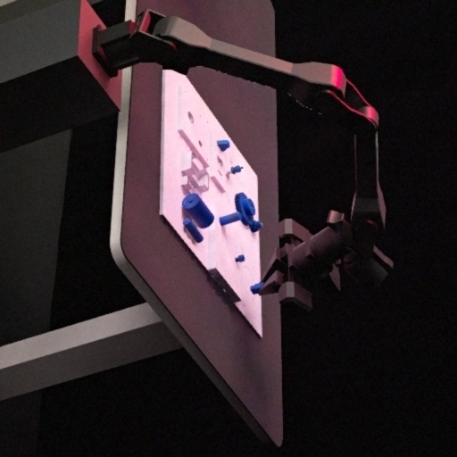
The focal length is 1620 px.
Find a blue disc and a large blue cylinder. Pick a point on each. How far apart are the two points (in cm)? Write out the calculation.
Blue disc: at (246, 218), depth ≈ 296.8 cm
Large blue cylinder: at (193, 211), depth ≈ 270.0 cm
Gap in the image plane ≈ 9.3 cm
Depth gap = 296.8 - 270.0 = 26.8 cm
Total distance = sqrt(gap in the image plane^2 + depth gap^2) = sqrt(9.3^2 + 26.8^2) = 28.4 cm
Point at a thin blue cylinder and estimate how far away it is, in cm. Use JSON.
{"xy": [196, 237], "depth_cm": 270.6}
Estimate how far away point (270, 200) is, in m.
3.19
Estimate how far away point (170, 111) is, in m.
2.79
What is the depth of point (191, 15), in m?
3.07
